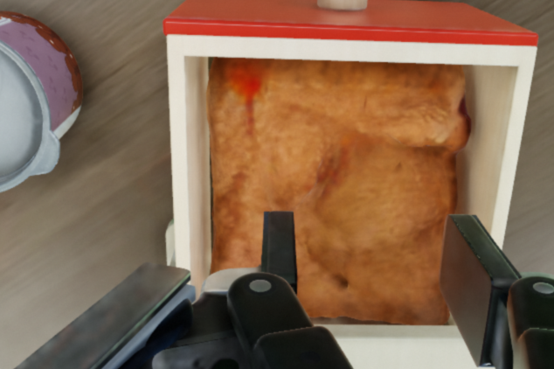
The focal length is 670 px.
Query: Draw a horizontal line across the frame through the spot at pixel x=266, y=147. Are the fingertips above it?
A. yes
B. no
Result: B
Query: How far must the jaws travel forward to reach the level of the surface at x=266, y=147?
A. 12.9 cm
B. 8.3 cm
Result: B
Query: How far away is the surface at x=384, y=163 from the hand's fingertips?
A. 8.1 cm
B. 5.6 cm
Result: A
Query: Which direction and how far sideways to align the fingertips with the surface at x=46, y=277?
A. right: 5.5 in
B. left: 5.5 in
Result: B
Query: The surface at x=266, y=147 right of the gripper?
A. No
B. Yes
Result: A
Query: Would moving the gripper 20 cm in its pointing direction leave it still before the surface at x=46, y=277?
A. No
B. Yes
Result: A
